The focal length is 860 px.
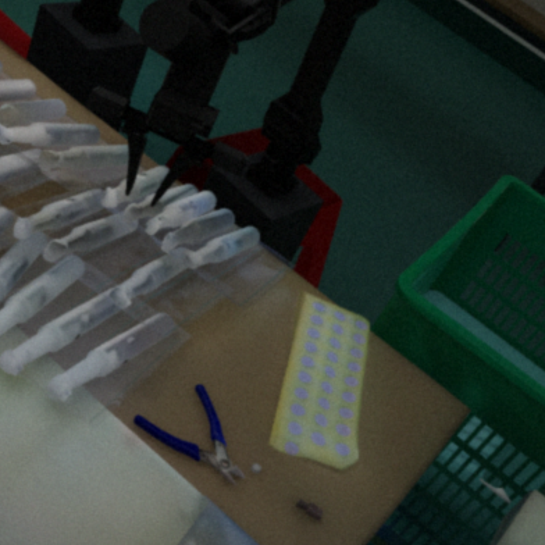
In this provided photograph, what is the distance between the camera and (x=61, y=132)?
1.20m

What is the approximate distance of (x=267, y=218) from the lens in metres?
1.35

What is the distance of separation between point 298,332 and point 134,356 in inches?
10.23

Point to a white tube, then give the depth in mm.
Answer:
(67, 334), 962 mm

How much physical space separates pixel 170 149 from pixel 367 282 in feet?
2.46

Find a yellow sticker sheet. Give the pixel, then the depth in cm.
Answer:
(323, 353), 116.2 cm

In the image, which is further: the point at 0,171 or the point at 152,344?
the point at 0,171

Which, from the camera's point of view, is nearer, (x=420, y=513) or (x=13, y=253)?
(x=13, y=253)

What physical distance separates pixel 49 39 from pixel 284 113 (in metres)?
0.53

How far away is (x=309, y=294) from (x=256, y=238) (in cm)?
11.0

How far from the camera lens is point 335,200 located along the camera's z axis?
202.2 centimetres

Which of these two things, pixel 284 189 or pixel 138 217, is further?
pixel 284 189

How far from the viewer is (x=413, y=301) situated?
123.3 centimetres

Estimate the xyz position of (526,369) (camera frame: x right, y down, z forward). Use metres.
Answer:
(0.514, 0.196, 1.727)

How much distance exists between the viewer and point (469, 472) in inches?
57.85

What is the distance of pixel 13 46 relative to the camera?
192.3cm

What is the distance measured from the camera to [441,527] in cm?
140.0

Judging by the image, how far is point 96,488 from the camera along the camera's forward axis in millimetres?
867

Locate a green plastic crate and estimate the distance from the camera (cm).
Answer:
(542, 423), 120.8 cm

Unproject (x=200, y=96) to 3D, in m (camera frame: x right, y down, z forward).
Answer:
(-0.080, -0.197, 0.974)
